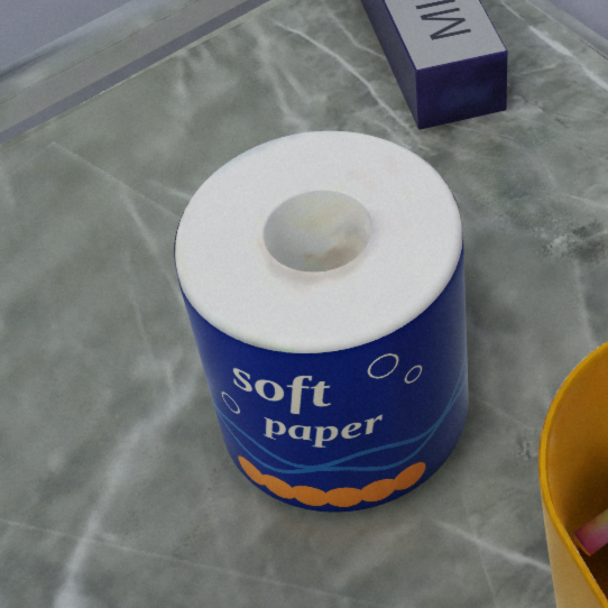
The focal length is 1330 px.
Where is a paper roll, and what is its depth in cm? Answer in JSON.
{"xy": [361, 360], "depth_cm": 45.6}
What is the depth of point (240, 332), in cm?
45.0
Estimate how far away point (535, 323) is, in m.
0.59
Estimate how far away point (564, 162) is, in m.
0.66
